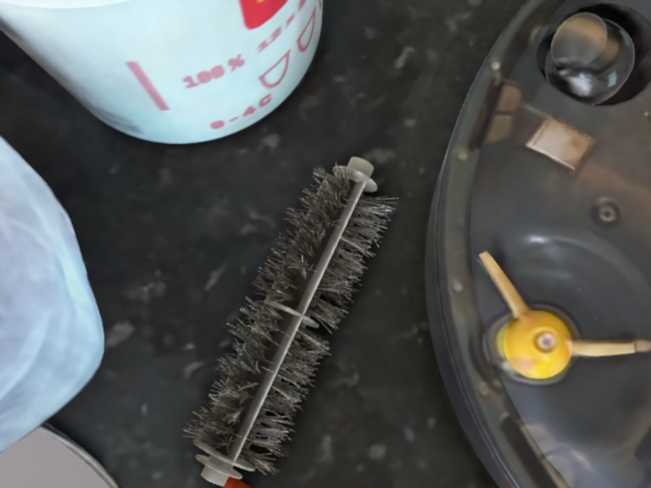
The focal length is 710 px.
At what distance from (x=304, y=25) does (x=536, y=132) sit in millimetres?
127

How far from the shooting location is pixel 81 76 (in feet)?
1.017

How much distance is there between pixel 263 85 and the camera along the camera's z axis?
1.169 feet

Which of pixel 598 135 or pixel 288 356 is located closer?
pixel 598 135

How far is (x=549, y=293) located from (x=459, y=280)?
0.036m

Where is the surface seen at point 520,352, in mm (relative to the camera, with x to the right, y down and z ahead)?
(76, 42, 273)

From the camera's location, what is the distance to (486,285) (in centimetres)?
29.0

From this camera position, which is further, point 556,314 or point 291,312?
point 291,312

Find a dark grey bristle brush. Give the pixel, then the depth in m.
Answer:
[227,421], 0.329 m

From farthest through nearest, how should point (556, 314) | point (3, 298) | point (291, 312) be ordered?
point (291, 312)
point (556, 314)
point (3, 298)

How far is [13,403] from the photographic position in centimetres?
25.7

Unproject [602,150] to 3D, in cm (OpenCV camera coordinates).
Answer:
(11.3, -3.8, 28.9)

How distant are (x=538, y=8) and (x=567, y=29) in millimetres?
35

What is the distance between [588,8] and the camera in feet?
1.015

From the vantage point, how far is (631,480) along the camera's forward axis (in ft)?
0.860

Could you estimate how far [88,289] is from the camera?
0.979 feet

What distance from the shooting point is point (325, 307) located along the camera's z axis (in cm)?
34.2

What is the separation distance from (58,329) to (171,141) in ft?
0.488
